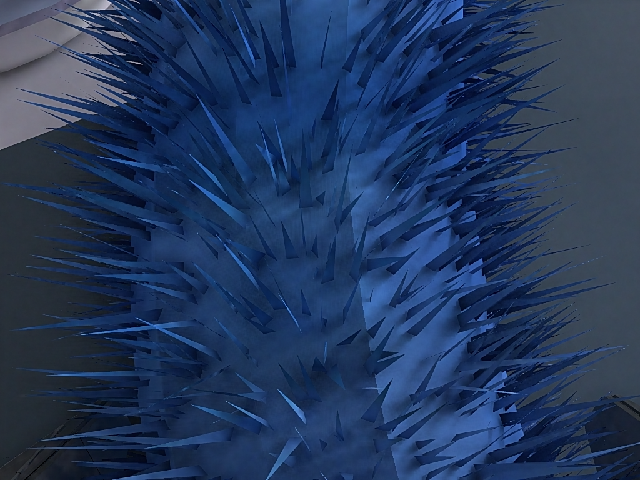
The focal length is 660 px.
Q: From the camera, how far is pixel (332, 272) (mm)? Answer in JSON.
A: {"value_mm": 86}
Q: Is pixel (205, 183) more than 100 mm from where the picture was taken? Answer in JSON.
A: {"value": false}
Q: Estimate how far from the lens pixel (175, 315) is. Give it in mm. Answer in JSON.
A: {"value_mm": 95}
